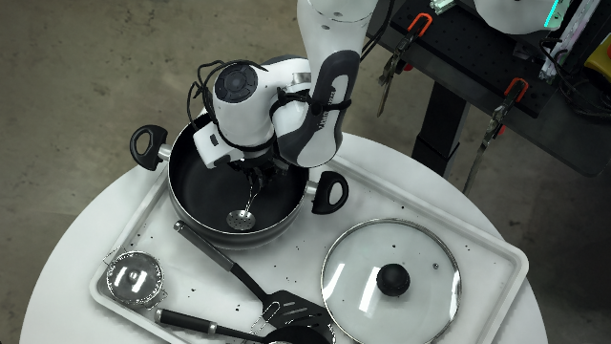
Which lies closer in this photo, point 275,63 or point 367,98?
point 275,63

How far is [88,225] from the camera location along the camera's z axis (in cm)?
237.6

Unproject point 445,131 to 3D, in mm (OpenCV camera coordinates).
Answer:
(274, -79, 2647)

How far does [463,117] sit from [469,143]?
0.704 meters

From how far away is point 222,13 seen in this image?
3382mm

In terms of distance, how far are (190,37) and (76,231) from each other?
107.7 centimetres

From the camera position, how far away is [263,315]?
2321 millimetres

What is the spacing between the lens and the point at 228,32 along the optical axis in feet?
11.031

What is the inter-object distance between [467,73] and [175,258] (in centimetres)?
60.5

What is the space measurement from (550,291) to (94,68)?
121.4 centimetres

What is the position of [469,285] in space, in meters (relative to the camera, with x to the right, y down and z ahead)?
(0.287, 0.199, 2.374)

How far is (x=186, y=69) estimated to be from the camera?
3311 millimetres

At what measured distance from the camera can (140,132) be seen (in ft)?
7.650

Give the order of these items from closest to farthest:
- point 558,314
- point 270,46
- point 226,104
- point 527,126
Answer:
point 226,104
point 527,126
point 558,314
point 270,46

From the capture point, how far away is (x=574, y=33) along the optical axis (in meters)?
2.383

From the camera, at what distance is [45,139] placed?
3.207m

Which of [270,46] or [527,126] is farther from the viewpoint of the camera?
[270,46]
